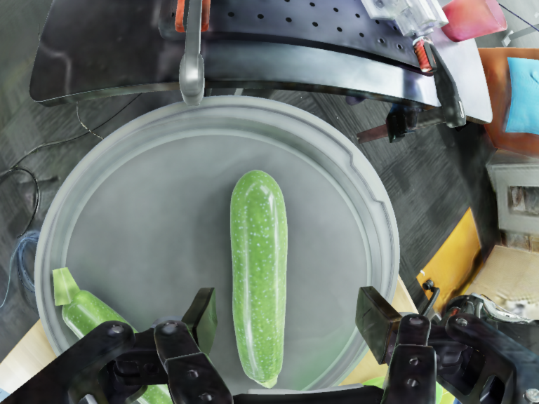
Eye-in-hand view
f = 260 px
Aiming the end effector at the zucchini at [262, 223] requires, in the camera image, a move up.
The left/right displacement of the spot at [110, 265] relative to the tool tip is 0.138 m to the left.
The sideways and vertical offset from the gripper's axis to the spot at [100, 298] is 0.153 m to the left and 0.035 m down.
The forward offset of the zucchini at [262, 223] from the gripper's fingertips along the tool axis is 0.043 m.
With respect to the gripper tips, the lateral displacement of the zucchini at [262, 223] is 0.014 m to the left.
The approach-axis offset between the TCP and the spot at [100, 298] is 0.046 m.
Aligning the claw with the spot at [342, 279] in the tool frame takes 0.059 m to the right and 0.030 m down.
